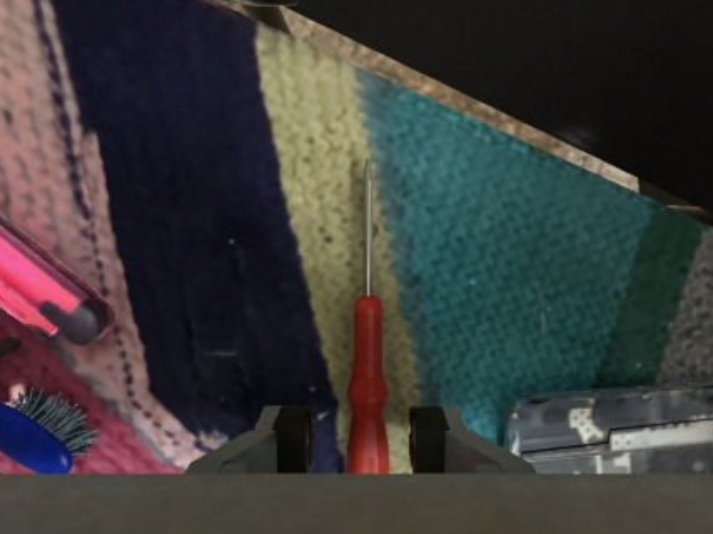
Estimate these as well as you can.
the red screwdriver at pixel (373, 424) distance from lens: 5.6 inches
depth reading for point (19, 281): 5.5 inches
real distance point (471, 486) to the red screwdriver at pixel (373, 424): 2.2 inches
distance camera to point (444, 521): 3.2 inches
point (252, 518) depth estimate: 3.2 inches
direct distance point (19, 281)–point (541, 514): 5.9 inches
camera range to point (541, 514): 3.2 inches
